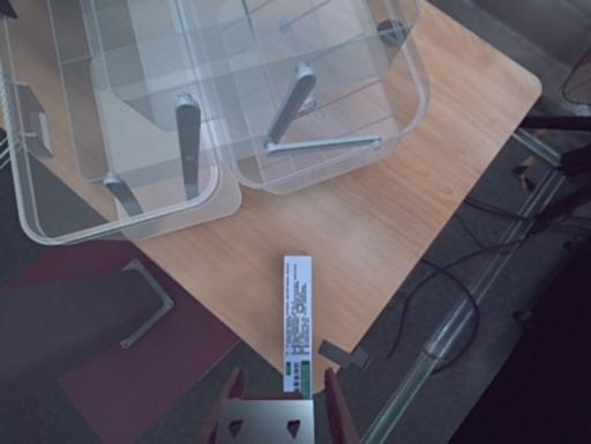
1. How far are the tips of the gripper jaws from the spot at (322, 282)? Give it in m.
around 0.148m
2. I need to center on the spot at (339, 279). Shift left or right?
right
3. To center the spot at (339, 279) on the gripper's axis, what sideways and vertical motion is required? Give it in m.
0.072m right, then 0.047m up
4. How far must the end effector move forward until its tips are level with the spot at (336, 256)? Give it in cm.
around 13.4cm
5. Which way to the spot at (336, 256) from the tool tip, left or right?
right
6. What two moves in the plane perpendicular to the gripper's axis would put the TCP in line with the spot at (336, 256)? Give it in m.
0.068m right, then 0.080m up
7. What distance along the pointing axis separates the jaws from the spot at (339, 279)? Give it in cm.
around 13.4cm
